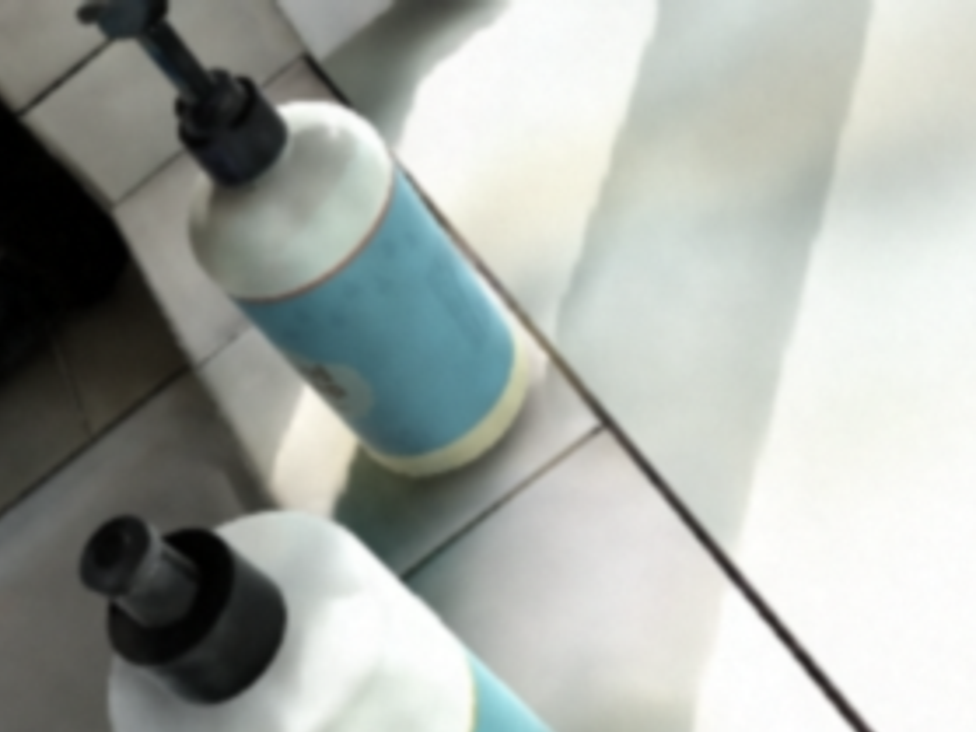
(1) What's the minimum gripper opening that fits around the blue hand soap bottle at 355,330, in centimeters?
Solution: Around 6.3 cm
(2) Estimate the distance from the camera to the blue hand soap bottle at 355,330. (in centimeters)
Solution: Around 44.9 cm
